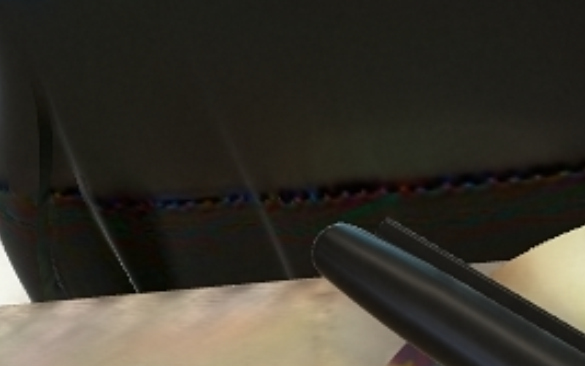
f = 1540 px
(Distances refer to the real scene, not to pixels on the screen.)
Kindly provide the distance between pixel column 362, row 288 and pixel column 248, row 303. 0.06m.
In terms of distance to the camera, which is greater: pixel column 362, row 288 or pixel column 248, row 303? Pixel column 248, row 303.
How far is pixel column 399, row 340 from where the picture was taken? 0.25m.
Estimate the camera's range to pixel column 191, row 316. 0.27m.
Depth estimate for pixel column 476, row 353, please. 0.19m.
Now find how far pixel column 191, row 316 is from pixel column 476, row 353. 0.08m.
